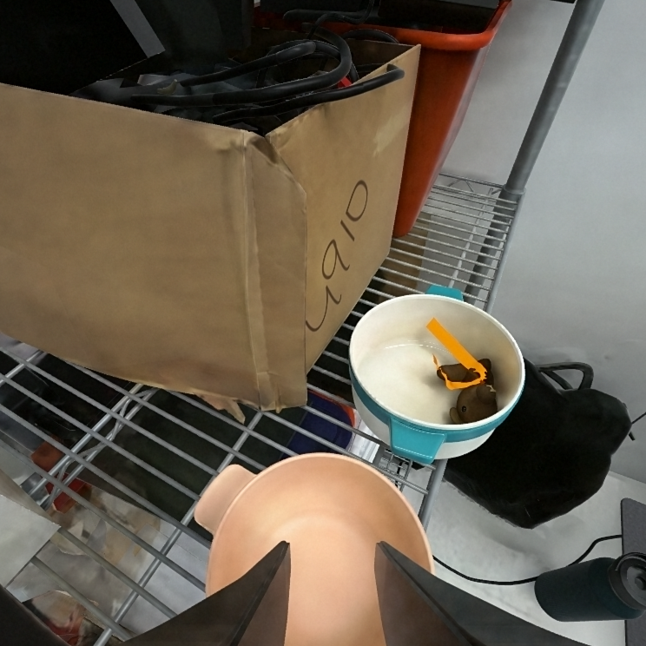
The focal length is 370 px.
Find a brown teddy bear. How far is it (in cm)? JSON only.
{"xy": [483, 395], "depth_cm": 28.0}
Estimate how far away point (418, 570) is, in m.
0.08
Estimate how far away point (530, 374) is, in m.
0.72
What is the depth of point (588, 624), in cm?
78.9
